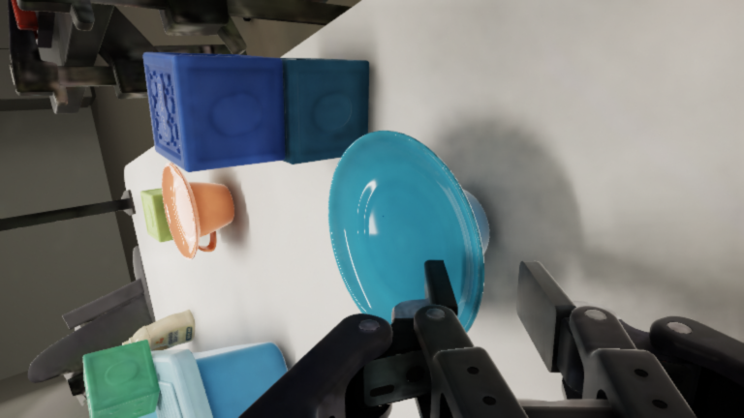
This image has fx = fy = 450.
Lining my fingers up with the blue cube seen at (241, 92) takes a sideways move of 11 cm left.
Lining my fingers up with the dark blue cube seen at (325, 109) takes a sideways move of 7 cm left.
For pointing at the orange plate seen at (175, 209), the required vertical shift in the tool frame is down.
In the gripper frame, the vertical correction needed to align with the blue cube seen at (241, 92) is 7 cm up.
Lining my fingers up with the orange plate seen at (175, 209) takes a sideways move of 25 cm left.
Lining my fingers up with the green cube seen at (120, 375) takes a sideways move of 27 cm left.
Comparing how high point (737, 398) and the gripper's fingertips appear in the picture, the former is lower.
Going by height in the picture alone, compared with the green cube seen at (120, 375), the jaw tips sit higher.
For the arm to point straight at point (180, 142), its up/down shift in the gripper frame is 4 cm up.
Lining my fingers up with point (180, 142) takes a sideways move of 13 cm left.
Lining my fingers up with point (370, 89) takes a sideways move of 4 cm left.
